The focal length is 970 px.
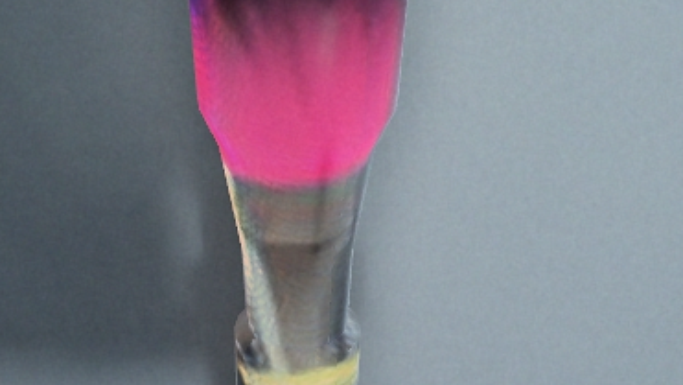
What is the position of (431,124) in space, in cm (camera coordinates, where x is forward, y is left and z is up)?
(12.1, -1.1, 0.9)

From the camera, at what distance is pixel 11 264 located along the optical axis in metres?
0.13

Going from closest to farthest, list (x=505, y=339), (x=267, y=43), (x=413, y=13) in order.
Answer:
1. (x=267, y=43)
2. (x=413, y=13)
3. (x=505, y=339)

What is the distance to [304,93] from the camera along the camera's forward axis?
3.75 inches

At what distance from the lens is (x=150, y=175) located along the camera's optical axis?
123 millimetres

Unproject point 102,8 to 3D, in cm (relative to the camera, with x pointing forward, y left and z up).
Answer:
(11.3, 2.8, 2.1)

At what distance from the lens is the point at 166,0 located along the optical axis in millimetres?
113

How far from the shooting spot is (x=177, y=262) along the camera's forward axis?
129 mm

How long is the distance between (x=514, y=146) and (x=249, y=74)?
4.2cm

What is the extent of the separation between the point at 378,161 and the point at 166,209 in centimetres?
2.8

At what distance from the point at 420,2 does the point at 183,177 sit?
0.04m

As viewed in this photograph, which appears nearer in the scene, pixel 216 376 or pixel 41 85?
pixel 41 85

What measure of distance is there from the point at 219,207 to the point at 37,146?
2.4 cm

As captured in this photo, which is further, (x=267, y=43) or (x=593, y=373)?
(x=593, y=373)

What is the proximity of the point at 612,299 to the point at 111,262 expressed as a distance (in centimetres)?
6.8

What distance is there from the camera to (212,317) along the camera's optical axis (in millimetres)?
134

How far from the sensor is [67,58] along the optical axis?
0.12 metres

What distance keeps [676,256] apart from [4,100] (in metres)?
0.09

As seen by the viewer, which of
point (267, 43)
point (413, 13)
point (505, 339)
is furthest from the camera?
point (505, 339)

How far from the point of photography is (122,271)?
0.13 metres

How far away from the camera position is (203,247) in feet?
0.42

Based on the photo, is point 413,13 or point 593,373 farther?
point 593,373

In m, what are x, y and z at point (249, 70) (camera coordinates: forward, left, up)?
(0.095, 0.009, 0.012)
